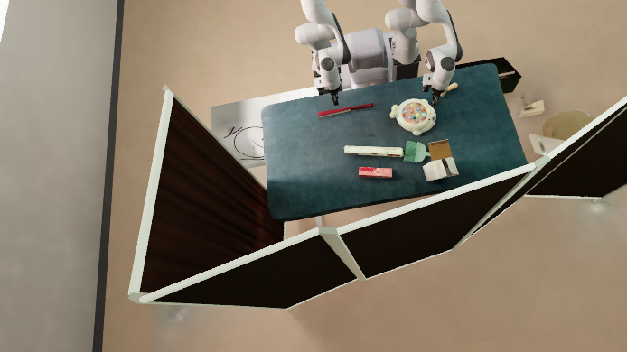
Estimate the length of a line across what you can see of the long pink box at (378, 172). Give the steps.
Real size ≈ 18.1 cm
Edges: (358, 171), (391, 173)
Size in pixels = √((391 - 358)² + (173 - 171)²) = 33 px
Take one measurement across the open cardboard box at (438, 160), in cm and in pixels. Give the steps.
Real size ≈ 19.3 cm
Edges: (434, 141), (442, 177)
Size in pixels = √((442 - 434)² + (177 - 141)²) = 37 px
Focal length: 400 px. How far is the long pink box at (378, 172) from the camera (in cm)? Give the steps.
Distance from the camera = focal length × real size / size in pixels = 400 × 18.1 / 33 = 219.4 cm
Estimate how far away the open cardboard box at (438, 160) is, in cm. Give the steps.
Distance from the camera = focal length × real size / size in pixels = 400 × 19.3 / 37 = 208.6 cm
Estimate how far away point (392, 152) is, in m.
2.19
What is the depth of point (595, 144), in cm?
184.1
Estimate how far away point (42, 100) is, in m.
2.60
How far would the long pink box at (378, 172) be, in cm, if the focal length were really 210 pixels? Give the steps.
Distance from the camera = focal length × real size / size in pixels = 210 × 18.1 / 33 = 115.2 cm
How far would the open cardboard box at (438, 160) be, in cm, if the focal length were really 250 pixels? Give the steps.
Distance from the camera = focal length × real size / size in pixels = 250 × 19.3 / 37 = 130.4 cm
